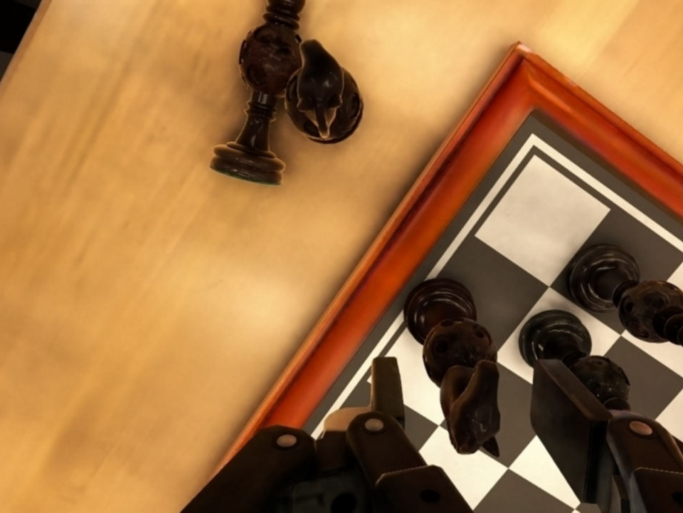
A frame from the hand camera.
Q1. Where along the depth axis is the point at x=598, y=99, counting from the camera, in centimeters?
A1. Roughly 22.8cm

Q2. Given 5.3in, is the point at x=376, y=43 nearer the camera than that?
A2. No

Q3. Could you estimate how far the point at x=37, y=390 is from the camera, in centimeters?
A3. Roughly 26.5cm

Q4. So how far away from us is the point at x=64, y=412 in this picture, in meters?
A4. Roughly 0.268m

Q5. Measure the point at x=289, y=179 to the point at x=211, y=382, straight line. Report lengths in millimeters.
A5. Roughly 106mm

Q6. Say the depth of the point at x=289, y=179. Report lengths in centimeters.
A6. Roughly 23.9cm

